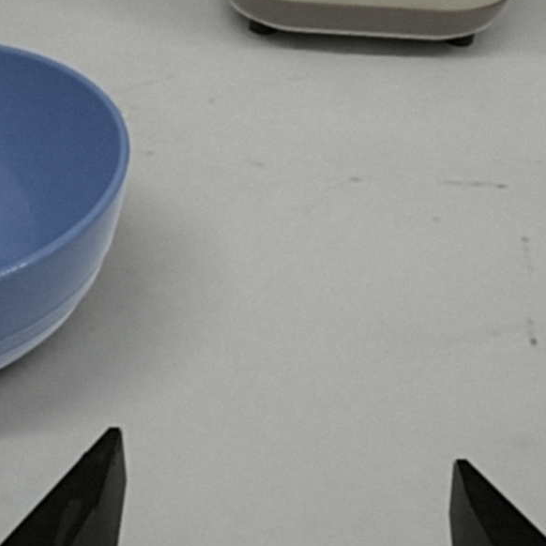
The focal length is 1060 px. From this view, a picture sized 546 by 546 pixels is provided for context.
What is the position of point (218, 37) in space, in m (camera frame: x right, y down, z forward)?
(-0.025, -0.108, 0.485)

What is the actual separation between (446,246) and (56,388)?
14.6 centimetres

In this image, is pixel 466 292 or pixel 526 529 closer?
pixel 526 529

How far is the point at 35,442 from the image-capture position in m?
0.303

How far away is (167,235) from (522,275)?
125 mm

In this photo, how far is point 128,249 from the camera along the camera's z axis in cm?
36.8

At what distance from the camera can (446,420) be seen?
1.035 ft

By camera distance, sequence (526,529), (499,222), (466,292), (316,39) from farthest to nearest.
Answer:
(316,39) > (499,222) > (466,292) > (526,529)

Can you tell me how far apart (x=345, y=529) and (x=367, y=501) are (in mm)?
11

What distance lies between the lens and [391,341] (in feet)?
1.115

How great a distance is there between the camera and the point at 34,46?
1.545 ft

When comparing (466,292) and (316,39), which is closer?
(466,292)

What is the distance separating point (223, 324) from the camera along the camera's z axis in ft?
1.123

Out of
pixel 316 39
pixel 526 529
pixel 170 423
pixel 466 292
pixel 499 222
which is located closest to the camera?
pixel 526 529

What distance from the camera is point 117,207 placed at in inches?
11.71

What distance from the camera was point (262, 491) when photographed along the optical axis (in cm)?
29.3

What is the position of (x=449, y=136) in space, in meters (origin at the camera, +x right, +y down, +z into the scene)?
(0.073, -0.056, 0.432)

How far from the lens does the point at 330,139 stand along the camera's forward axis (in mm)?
426

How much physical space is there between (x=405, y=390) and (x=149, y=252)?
0.339 ft

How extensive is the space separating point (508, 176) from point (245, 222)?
10.8 centimetres

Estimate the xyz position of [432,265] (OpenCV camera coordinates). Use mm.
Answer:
(56, -2, 369)

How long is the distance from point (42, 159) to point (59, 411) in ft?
0.295
